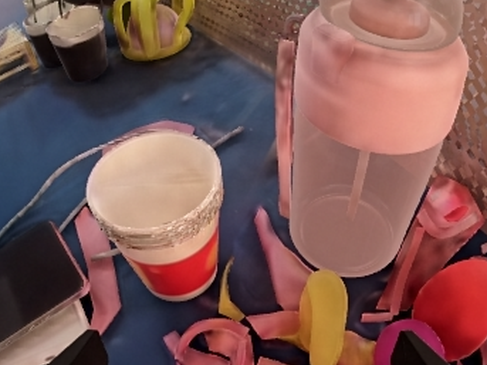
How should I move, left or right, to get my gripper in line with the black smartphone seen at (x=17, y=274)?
Left.
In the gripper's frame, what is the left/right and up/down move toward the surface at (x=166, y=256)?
Aligning the claw with the surface at (x=166, y=256) in the gripper's own frame takes 4.5 cm left and 4.7 cm down.
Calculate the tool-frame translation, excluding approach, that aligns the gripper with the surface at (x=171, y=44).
Needs 10.1 cm left and 0.4 cm up to point at the surface at (x=171, y=44).
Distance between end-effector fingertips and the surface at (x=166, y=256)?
approx 11.7 cm
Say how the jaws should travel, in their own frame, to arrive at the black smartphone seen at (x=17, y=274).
Measured from the fingertips in the gripper frame, the black smartphone seen at (x=17, y=274) lies 16.4 cm left, 8.7 cm down and 11.7 cm forward.
